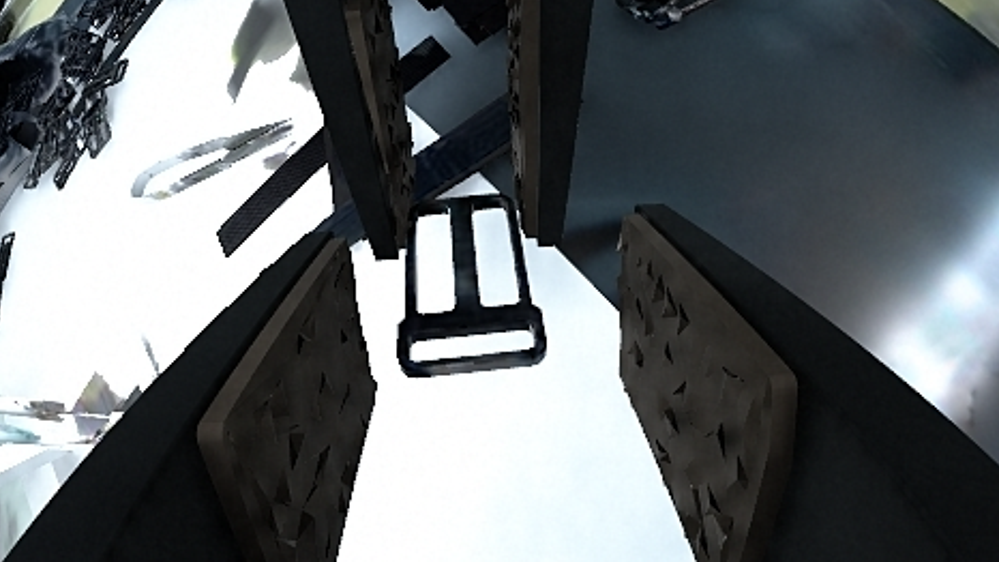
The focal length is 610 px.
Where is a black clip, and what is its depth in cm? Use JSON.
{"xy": [453, 320], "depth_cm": 9.0}
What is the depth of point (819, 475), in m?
0.034
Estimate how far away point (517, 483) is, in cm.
18.1
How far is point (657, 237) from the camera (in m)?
0.065
